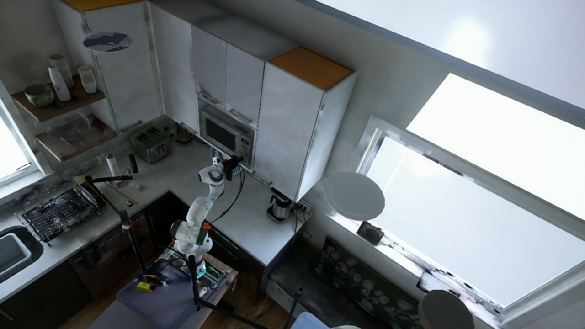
- Could you work out the distance between pixel (268, 219) and the floral cushion at (377, 295)?
- around 3.6 ft
- What's the range from the camera to the floral cushion at (377, 295)?
- around 8.3 ft
- Check: pixel (268, 219) nearer than 5 ft to camera?
- no
- What's the range from the camera to the dish drying rack at (65, 208)?
- around 7.7 ft
- Less than 3 ft from the camera: is that where the cabinet door at (283, 149) is?
- no
- Relative to the camera, is pixel (308, 90) nearer than pixel (91, 80)?
- yes
- Determine the distance from the cabinet door at (283, 149) to pixel (308, 90).
- around 1.6 ft
